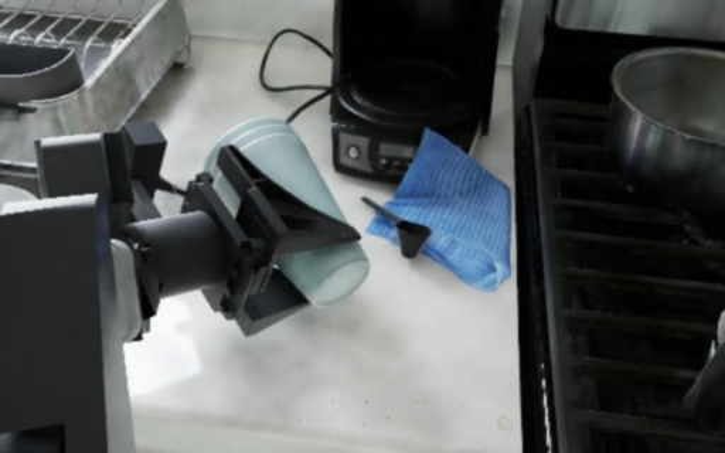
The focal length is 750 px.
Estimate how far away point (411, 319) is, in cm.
64.6
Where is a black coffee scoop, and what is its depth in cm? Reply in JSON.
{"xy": [419, 235], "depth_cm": 67.7}
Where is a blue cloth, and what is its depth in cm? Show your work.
Pixel: (469, 207)
Edge pixels: (403, 177), (510, 246)
Apparent size = √((510 - 403)² + (246 - 177)²) = 127 px
Actual size ≈ 13.3 cm
Depth = focal length · actual size / apparent size = 750 · 13.3 / 127 = 78.5 cm
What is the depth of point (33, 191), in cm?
76.7
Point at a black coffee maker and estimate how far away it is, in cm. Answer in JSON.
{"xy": [387, 94], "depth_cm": 83.7}
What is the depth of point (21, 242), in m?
0.21
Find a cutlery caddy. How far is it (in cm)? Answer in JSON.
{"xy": [20, 71], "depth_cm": 69.7}
